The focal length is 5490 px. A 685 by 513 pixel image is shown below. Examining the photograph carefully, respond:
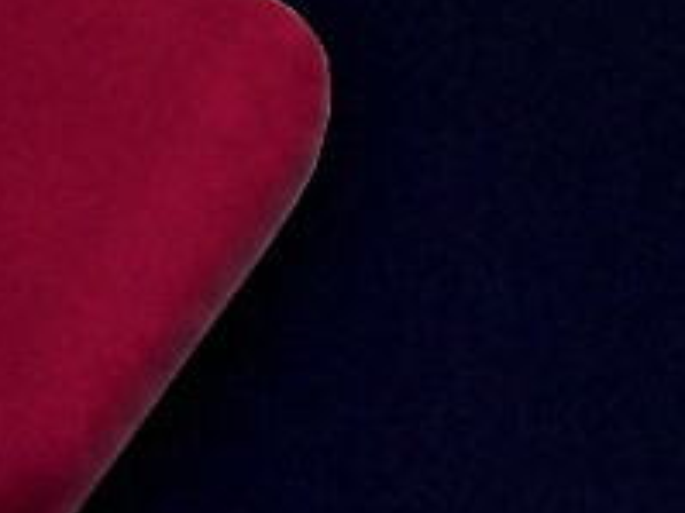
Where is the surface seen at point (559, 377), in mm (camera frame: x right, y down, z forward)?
(15, 8, 376)

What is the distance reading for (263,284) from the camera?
38.0cm

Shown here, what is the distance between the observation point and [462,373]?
0.377m

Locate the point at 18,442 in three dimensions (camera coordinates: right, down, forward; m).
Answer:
(-0.021, 0.012, 0.352)

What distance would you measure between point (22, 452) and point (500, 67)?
0.169 feet

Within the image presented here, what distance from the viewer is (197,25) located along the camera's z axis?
37.2cm

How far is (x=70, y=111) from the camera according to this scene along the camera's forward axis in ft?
1.201

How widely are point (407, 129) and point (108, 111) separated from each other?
26 mm

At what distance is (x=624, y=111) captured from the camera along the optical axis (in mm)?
381

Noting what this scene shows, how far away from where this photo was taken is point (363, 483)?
375mm

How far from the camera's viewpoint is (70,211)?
361 millimetres

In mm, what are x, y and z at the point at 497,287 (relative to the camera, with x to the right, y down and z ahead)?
(11, 2, 379)

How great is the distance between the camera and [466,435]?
37.5cm

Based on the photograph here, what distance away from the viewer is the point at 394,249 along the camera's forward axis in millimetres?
380
